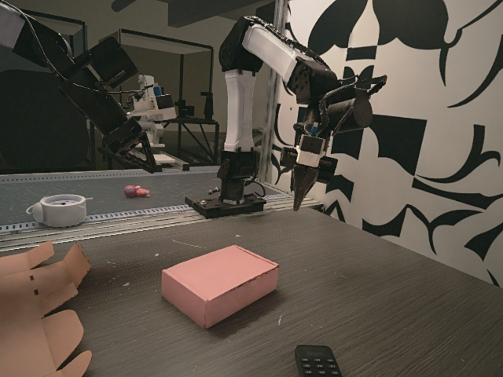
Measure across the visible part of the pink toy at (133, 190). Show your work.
Actual span ≈ 6.7 cm
Endpoints: (124, 190), (149, 192)
Apparent span = √((149 - 124)² + (192 - 190)²) = 25 px
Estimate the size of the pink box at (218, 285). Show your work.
Actual span ≈ 17.1 cm
Endpoints: (173, 304), (275, 263)
Apparent span = √((275 - 173)² + (304 - 263)²) = 110 px
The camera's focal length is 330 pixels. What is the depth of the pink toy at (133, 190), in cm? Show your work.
Distance = focal length · actual span / apparent span = 330 · 6.7 / 25 = 88.4 cm
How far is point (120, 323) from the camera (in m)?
0.420
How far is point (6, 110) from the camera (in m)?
1.800
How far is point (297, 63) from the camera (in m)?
0.616
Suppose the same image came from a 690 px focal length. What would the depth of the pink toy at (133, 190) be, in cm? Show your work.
Distance = focal length · actual span / apparent span = 690 · 6.7 / 25 = 184.9 cm
